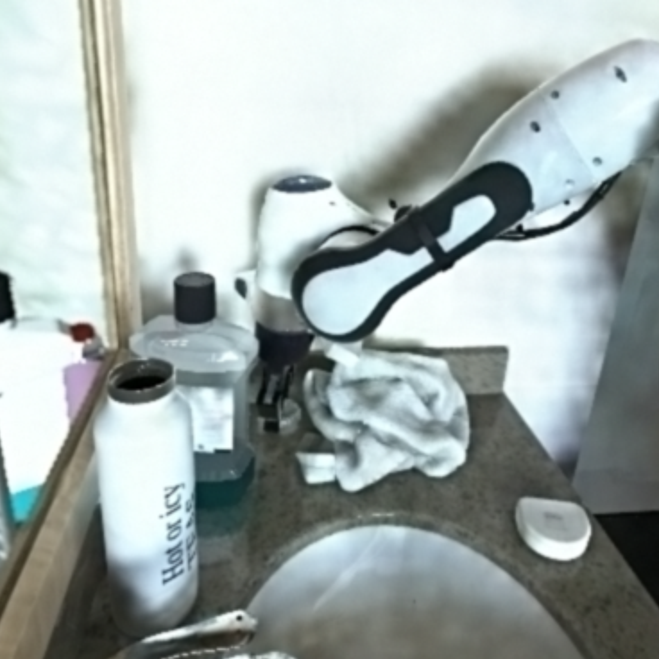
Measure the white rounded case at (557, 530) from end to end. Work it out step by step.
True span ≈ 7.9 cm
Opposite edges: (517, 525), (590, 534)
Apparent span = sqrt((590 - 517)^2 + (534 - 525)^2) = 74 px
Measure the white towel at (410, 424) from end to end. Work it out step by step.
True span ≈ 22.7 cm
Opposite edges: (308, 414), (468, 430)
Apparent span = sqrt((468 - 308)^2 + (430 - 414)^2) = 161 px
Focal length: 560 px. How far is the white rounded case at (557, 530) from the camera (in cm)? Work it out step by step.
Distance from the camera = focal length * true span / apparent span = 560 * 7.9 / 74 = 59.8 cm
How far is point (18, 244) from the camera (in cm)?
38.1
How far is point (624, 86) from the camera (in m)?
0.477
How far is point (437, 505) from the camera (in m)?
0.668
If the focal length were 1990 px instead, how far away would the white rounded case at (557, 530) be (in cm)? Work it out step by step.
Distance from the camera = focal length * true span / apparent span = 1990 * 7.9 / 74 = 212.4 cm
